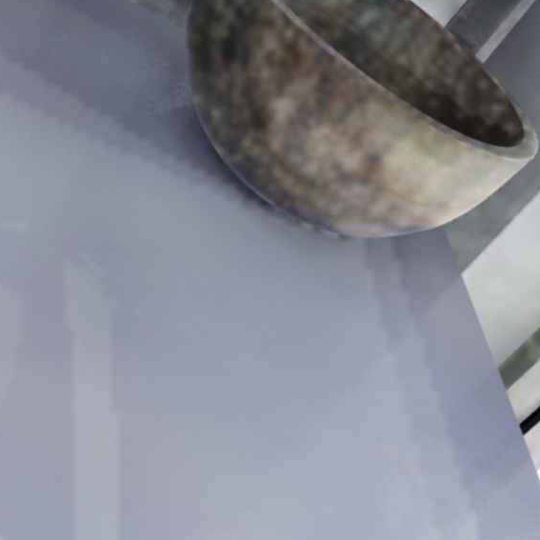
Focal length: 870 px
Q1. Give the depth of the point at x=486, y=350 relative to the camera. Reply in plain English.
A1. Around 29.1 inches.

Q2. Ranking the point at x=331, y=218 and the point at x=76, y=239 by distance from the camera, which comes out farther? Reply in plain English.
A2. The more distant is the point at x=331, y=218.

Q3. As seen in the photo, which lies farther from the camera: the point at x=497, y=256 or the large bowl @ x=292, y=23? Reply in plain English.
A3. The point at x=497, y=256 is the farther one.

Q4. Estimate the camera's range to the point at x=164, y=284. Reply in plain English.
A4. 21.6 inches from the camera.

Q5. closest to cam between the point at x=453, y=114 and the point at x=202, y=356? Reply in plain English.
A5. I'd say the point at x=202, y=356.

